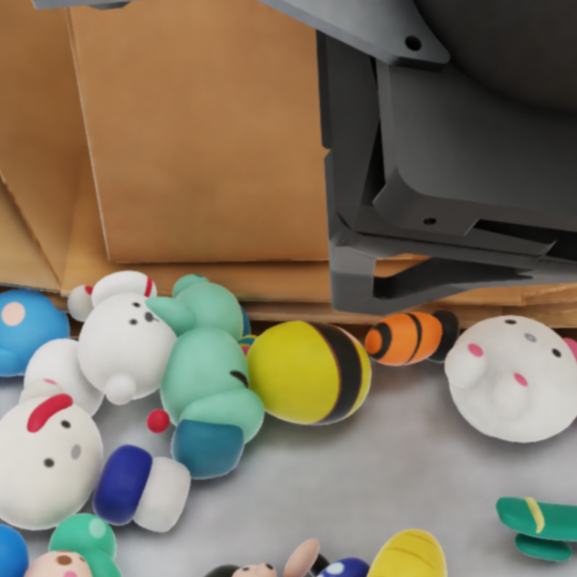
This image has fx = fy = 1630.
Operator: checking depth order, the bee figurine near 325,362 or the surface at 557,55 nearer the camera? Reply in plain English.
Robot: The surface at 557,55 is nearer.
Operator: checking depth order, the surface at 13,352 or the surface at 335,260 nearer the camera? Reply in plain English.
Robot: The surface at 335,260 is nearer.
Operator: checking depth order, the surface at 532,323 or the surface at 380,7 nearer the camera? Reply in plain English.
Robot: The surface at 380,7 is nearer.
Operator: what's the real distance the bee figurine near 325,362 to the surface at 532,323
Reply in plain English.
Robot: Straight line: 6.9 centimetres.
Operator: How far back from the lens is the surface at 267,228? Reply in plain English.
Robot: The depth is 52.7 centimetres.
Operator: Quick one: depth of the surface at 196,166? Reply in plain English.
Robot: That's 50.6 centimetres.
